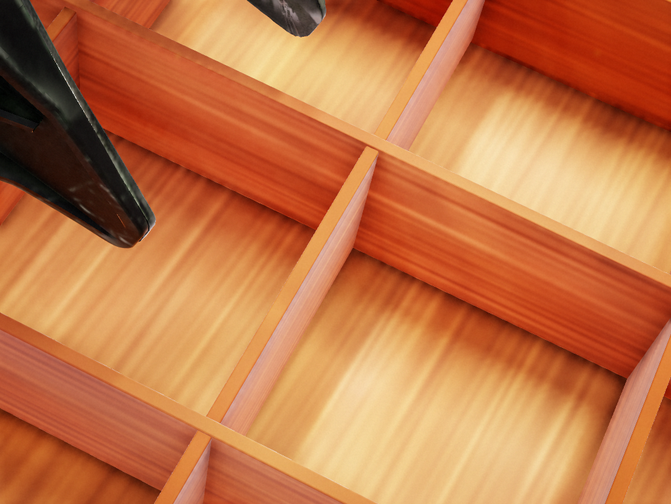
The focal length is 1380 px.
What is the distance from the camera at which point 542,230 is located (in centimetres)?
32.9

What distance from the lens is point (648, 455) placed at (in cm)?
35.3

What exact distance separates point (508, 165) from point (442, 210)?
0.198 feet

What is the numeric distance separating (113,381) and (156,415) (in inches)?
0.46

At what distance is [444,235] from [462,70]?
80mm

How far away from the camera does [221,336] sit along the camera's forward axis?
0.356 metres

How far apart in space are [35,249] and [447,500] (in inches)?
4.92

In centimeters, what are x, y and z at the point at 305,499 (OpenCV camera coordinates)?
(-0.6, 5.3, 29.5)

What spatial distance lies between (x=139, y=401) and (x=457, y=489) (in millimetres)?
91

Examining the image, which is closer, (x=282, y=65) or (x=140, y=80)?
(x=140, y=80)

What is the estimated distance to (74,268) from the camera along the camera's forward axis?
36.1cm

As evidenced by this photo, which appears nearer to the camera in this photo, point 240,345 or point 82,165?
point 82,165

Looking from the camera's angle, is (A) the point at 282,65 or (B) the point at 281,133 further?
(A) the point at 282,65

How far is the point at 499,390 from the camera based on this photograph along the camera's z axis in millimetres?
358

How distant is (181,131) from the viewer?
1.203ft

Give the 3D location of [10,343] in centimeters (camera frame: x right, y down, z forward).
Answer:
(-7.1, 2.0, 30.2)

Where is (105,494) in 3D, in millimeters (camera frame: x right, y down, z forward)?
(-55, 58, 331)

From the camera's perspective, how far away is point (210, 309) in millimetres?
360

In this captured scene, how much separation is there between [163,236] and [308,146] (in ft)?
0.167

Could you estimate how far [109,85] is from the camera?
0.365 meters

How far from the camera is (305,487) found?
0.951ft

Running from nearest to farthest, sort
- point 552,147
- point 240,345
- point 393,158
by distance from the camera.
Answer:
point 393,158, point 240,345, point 552,147

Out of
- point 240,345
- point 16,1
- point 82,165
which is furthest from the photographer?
point 240,345
